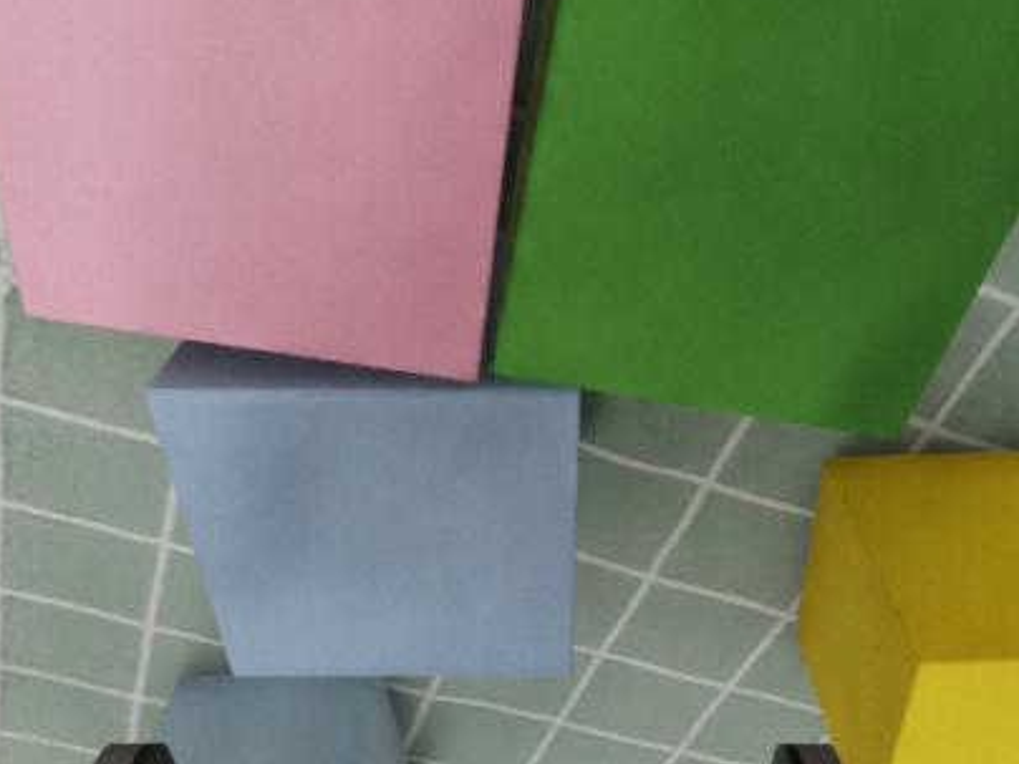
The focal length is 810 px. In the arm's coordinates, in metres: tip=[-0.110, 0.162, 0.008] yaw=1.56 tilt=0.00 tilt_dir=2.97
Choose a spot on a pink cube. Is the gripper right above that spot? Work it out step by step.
Pink cube: at (238, 155)
Where the gripper would land: (488, 576)
Gap right in the picture ≈ -0.031 m
Gap up in the picture ≈ 0.079 m
Picture right, in the arm's axes = (cos(yaw), sin(yaw)) = (cos(1.56), sin(1.56)) = (0.011, 1.000)
Picture up, in the arm's axes = (-sin(yaw), cos(yaw)) = (-1.000, 0.011)
Move = gap right · picture right + gap up · picture up = -0.031 · (0.011, 1.000) + 0.079 · (-1.000, 0.011) = (-0.079, -0.030) m
New position = tip + move = (-0.110, 0.162) + (-0.079, -0.030) = (-0.189, 0.132) m
Length of the move = √((-0.079)² + (-0.030)²) = 0.085 m
Lined up (within 0.02 m)? 0.085 ≥ 0.02, so no
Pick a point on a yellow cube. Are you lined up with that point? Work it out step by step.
Yellow cube: at (977, 707)
Where the gripper would land: (488, 576)
Gap right in the picture ≈ 0.103 m
Gap up in the picture ≈ -0.039 m
Picture right, in the arm's axes = (cos(yaw), sin(yaw)) = (cos(1.56), sin(1.56)) = (0.011, 1.000)
Picture up, in the arm's axes = (-sin(yaw), cos(yaw)) = (-1.000, 0.011)
Move = gap right · picture right + gap up · picture up = 0.103 · (0.011, 1.000) + (-0.039) · (-1.000, 0.011) = (0.040, 0.103) m
New position = tip + move = (-0.110, 0.162) + (0.040, 0.103) = (-0.070, 0.265) m
Length of the move = √(0.040² + 0.103²) = 0.110 m
Lined up (within 0.02 m)? 0.110 ≥ 0.02, so no
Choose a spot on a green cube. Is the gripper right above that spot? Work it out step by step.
Green cube: at (846, 54)
Where the gripper would land: (488, 576)
Gap right in the picture ≈ 0.048 m
Gap up in the picture ≈ 0.091 m
Picture right, in the arm's axes = (cos(yaw), sin(yaw)) = (cos(1.56), sin(1.56)) = (0.011, 1.000)
Picture up, in the arm's axes = (-sin(yaw), cos(yaw)) = (-1.000, 0.011)
Move = gap right · picture right + gap up · picture up = 0.048 · (0.011, 1.000) + 0.091 · (-1.000, 0.011) = (-0.090, 0.049) m
New position = tip + move = (-0.110, 0.162) + (-0.090, 0.049) = (-0.200, 0.211) m
Length of the move = √((-0.090)² + 0.049²) = 0.102 m
Lined up (within 0.02 m)? 0.102 ≥ 0.02, so no
